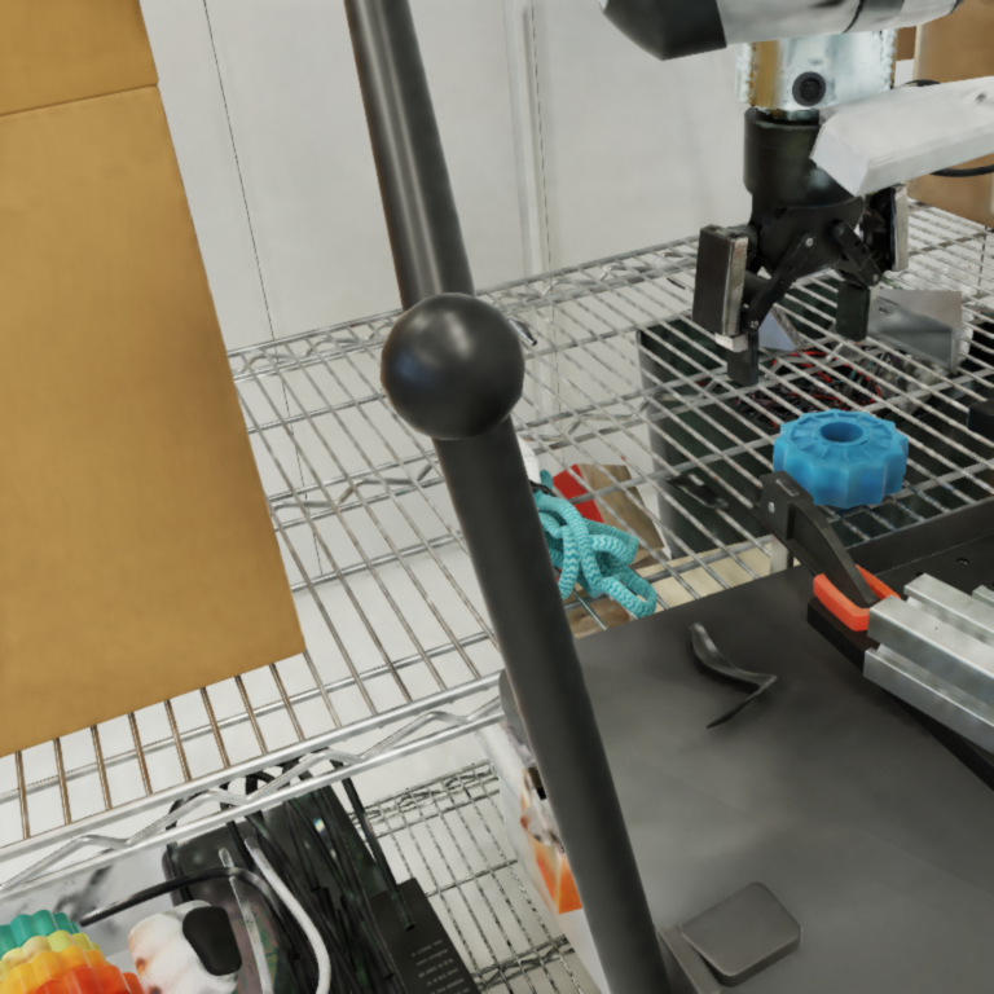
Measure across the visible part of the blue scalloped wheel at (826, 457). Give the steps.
True size ≈ 8.1 cm
Endpoints: (774, 452), (905, 465)
Size in pixels = √((905 − 774)² + (465 − 452)²) = 132 px
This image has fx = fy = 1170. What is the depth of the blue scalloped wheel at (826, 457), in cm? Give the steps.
Distance from the camera = focal length × true size / size in pixels = 1170 × 8.1 / 132 = 71.8 cm
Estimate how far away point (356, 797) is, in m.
1.142
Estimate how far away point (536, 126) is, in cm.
173.2
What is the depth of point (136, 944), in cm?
98.7
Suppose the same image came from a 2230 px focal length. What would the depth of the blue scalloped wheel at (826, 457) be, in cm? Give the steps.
Distance from the camera = focal length × true size / size in pixels = 2230 × 8.1 / 132 = 136.8 cm
